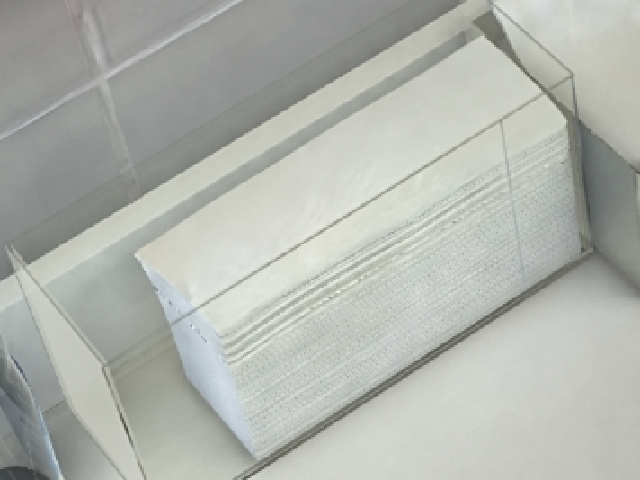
Input: What's the depth to the point at x=628, y=227?
Output: Around 1.41 meters.
Input: The point at x=617, y=184 is how far from the camera?
Output: Around 1.39 meters.
Input: Now find how far the clear napkin holder at x=405, y=301 is from the point at x=392, y=162.
Output: Around 0.08 meters.
Input: camera to the clear napkin holder at x=405, y=301 distance pls
Output: Around 1.39 meters.
Input: depth from camera for the grey napkin holder at x=613, y=196
Output: Around 1.40 meters.
Input: What's the distance to the point at x=425, y=94 from the camera position?
Output: Around 1.40 meters.
Input: Tell me if the point at x=189, y=308 is nearer to the camera than 0.92 meters. Yes or no?
Output: No.
